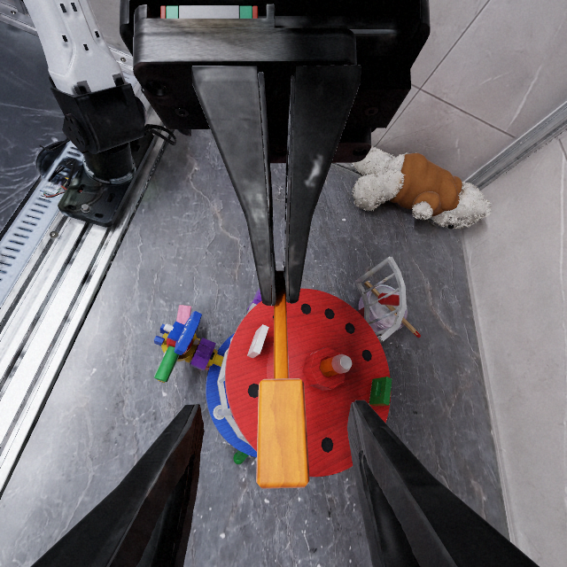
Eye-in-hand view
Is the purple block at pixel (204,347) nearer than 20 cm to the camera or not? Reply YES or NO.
NO
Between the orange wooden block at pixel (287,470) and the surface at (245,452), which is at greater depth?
the surface at (245,452)
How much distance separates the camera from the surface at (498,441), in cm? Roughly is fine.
approx. 56 cm
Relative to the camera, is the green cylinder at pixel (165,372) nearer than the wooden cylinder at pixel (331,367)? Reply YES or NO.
NO
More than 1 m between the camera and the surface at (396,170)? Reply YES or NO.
NO
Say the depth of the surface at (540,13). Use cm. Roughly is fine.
approx. 48 cm
